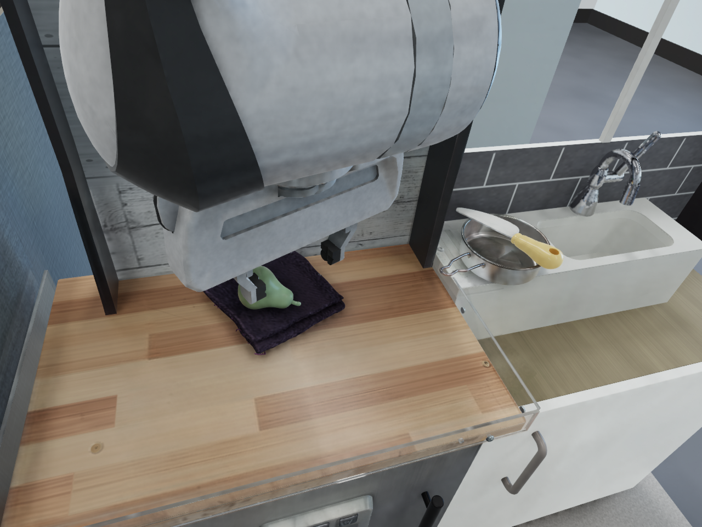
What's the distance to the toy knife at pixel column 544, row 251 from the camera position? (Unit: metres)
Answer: 0.460 m
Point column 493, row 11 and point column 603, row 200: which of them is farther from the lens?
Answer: point column 603, row 200
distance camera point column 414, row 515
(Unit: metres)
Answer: 0.538 m
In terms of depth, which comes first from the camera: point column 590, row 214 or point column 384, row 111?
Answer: point column 384, row 111
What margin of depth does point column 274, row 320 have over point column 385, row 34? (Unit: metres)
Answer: 0.268 m
